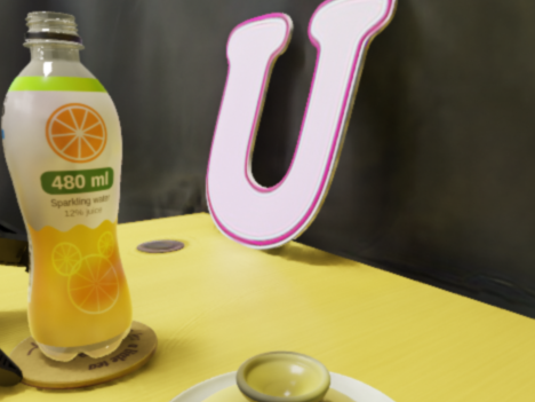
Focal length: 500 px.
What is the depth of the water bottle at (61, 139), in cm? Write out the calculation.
Physical size ≈ 19.9 cm
Endpoints: (47, 11), (85, 353)
Size in pixels = √((85 - 47)² + (353 - 11)²) = 344 px
Distance = focal length · physical size / size in pixels = 500 · 19.9 / 344 = 28.9 cm
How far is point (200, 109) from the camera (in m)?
0.766
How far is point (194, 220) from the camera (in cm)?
74.7
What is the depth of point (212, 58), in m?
0.757
